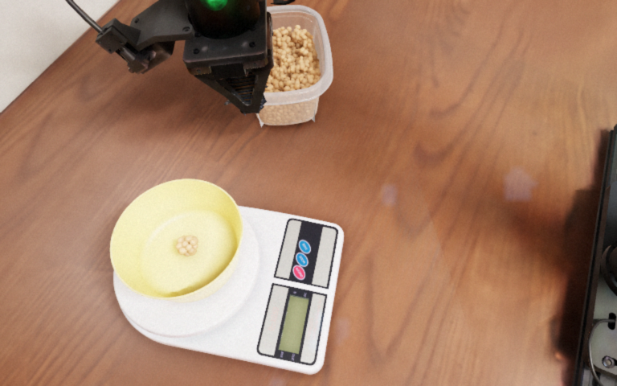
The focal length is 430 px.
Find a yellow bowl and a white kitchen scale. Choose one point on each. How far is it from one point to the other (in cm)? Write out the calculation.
Yellow bowl: at (157, 277), depth ≈ 41.7 cm
White kitchen scale: at (265, 318), depth ≈ 41.2 cm
Offset in the image plane ≈ 11.0 cm
Depth offset = 41.7 - 41.2 = 0.5 cm
Total distance = √(offset in the image plane² + depth offset²) = √(11.0² + 0.5²) = 11.0 cm
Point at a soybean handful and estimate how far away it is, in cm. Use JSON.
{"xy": [312, 57], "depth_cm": 55.5}
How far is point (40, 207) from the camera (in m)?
0.512
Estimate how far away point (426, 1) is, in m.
0.677
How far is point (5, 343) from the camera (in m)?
0.432
